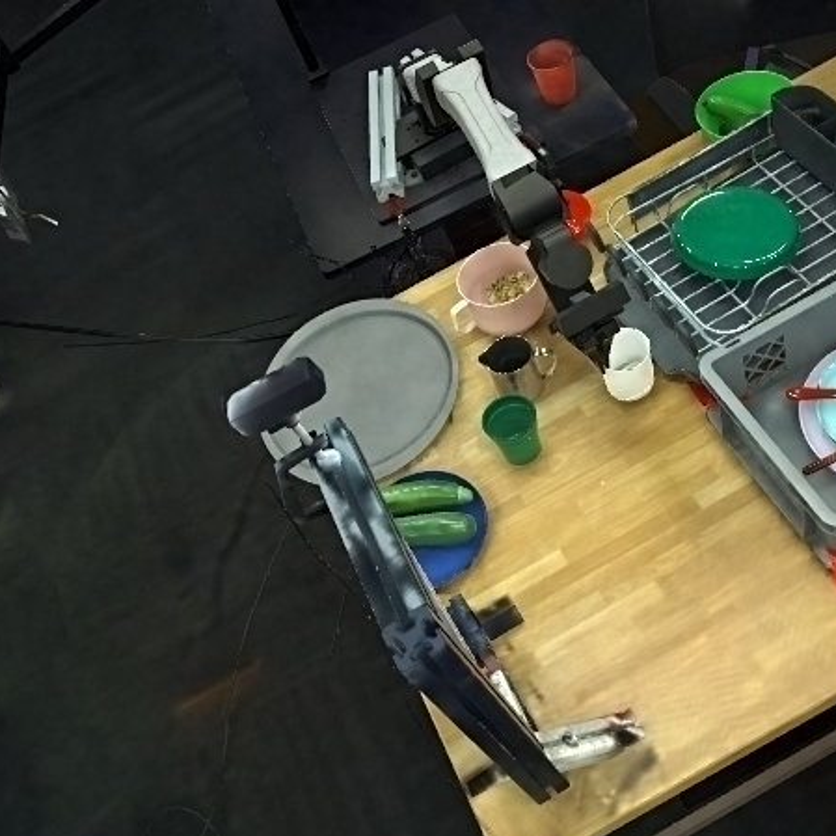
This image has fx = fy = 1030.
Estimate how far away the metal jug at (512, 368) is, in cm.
151.6
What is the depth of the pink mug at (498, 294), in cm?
163.5
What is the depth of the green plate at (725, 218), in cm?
142.8
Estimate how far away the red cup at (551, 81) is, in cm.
168.0
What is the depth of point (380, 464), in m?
1.489
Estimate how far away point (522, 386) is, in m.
1.450
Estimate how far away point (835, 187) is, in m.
1.460
